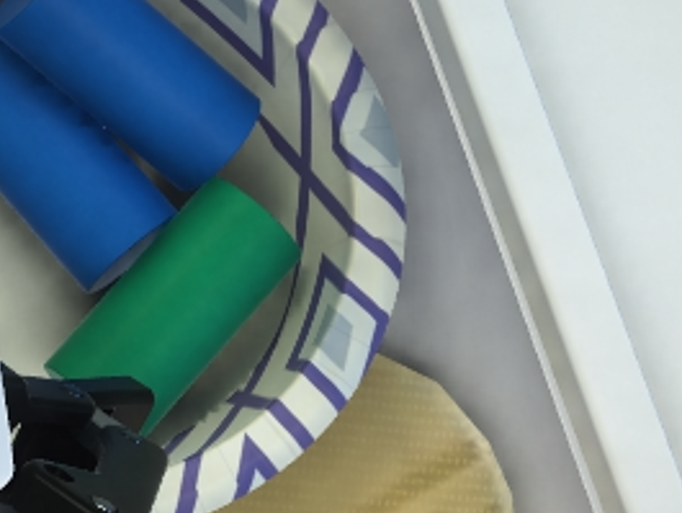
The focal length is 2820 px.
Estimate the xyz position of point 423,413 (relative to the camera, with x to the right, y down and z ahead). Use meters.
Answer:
(0.019, 0.037, 0.661)

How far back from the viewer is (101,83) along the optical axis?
2.091 feet

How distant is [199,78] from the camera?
2.112 feet

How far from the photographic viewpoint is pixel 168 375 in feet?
2.080

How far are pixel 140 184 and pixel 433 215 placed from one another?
76 millimetres

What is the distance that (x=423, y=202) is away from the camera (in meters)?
0.682

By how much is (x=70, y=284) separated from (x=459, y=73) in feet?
0.459

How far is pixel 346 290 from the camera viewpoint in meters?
0.632

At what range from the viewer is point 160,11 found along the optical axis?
26.20 inches

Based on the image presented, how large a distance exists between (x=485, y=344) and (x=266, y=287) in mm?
61

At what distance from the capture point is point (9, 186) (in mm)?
648

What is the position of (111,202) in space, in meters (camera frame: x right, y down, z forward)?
(-0.052, -0.012, 0.642)

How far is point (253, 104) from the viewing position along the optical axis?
2.141ft
